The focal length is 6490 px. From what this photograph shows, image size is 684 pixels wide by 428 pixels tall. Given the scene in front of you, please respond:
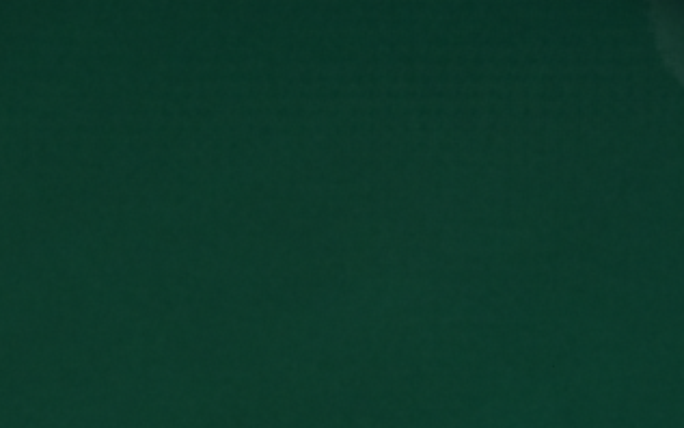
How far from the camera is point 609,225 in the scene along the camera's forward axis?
1.056 metres

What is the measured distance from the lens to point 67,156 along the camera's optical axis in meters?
1.110

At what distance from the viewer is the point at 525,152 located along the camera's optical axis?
3.529 ft

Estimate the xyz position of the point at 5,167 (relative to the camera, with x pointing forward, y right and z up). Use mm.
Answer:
(1112, -58, 8)

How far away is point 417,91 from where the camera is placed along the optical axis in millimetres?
1095

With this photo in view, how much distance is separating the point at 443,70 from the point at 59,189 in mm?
68

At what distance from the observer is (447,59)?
3.607ft

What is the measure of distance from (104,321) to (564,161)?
0.264 ft

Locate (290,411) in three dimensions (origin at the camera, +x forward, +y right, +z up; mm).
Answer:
(1045, -8, -32)

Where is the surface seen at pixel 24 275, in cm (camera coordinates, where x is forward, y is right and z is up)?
(109.0, -5.3, -1.0)

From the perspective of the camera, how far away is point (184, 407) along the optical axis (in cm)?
105.3

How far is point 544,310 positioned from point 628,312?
0.58 inches

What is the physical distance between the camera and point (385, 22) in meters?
1.112

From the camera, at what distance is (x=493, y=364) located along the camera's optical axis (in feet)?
3.410

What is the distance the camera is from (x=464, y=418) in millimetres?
1032

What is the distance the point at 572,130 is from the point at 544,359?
2.15 inches
